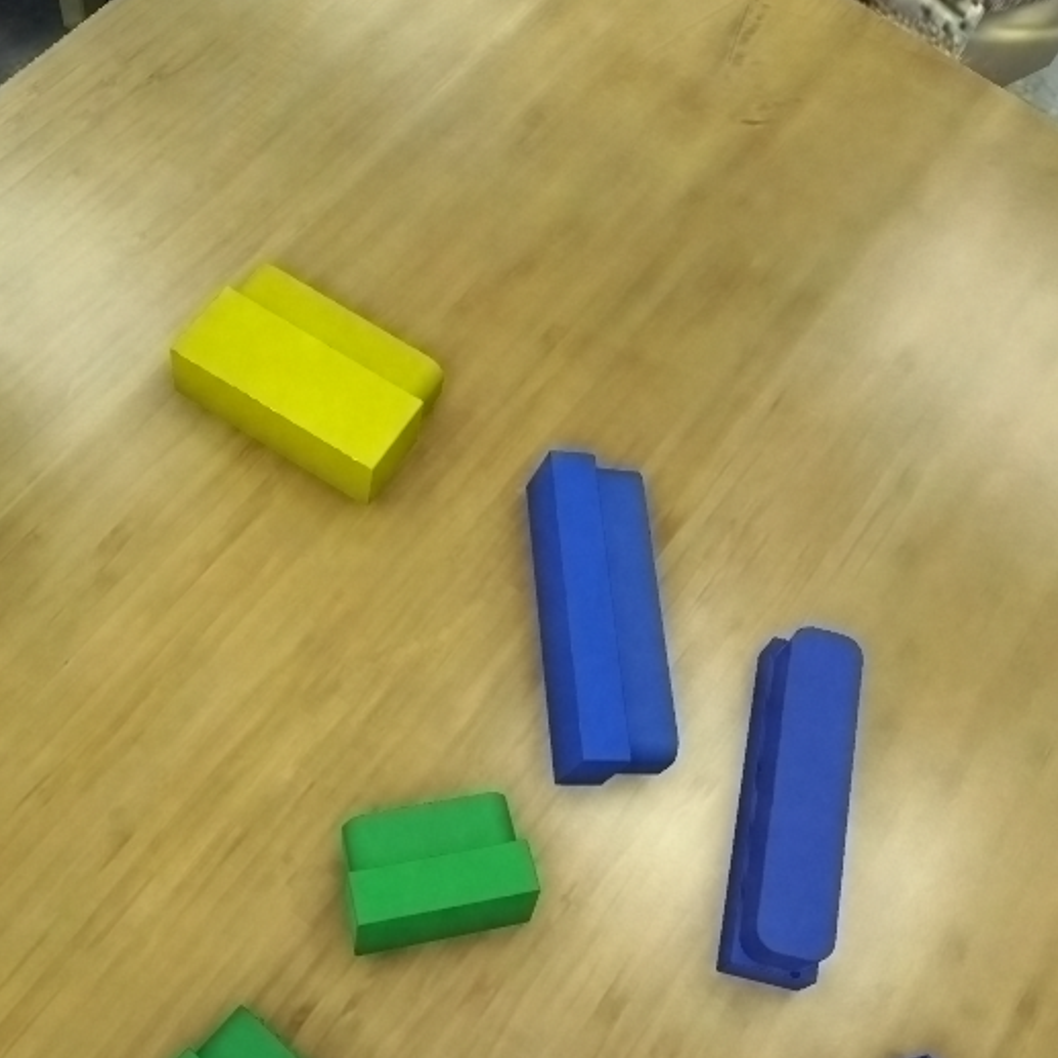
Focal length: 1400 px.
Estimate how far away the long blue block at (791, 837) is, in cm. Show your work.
True span ≈ 13.0 cm
Endpoints: (772, 983), (819, 628)
Span in pixels = √((819 - 772)² + (983 - 628)²) = 358 px
Depth = focal length · true span / span in pixels = 1400 · 13.0 / 358 = 50.8 cm
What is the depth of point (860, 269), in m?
0.659
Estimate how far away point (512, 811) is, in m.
0.522
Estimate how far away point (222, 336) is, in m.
0.558
